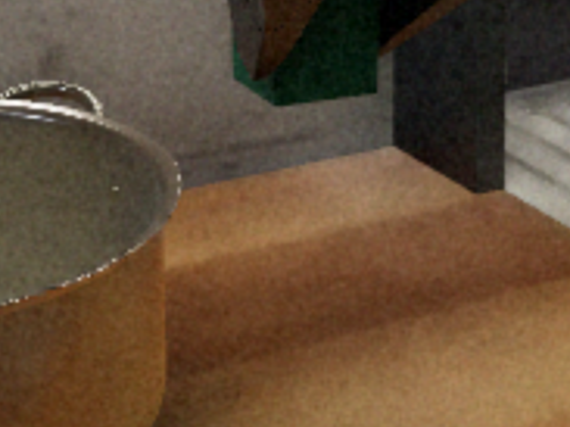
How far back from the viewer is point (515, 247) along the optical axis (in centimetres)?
47.0

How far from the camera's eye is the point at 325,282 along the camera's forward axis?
0.451 m

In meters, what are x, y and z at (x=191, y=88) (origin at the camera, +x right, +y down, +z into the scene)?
(-0.030, -0.040, 0.503)

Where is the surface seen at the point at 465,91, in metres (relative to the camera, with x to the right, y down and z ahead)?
(0.057, -0.038, 0.500)

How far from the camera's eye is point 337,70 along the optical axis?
0.401m

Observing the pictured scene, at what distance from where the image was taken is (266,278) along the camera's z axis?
17.83 inches

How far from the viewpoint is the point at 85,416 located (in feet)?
1.086

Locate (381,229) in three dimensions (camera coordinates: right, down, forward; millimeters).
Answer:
(29, 5, 484)

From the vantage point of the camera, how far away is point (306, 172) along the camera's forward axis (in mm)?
526

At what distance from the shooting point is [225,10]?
0.499 metres

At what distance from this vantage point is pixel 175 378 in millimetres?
401

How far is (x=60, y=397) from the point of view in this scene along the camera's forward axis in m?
0.324
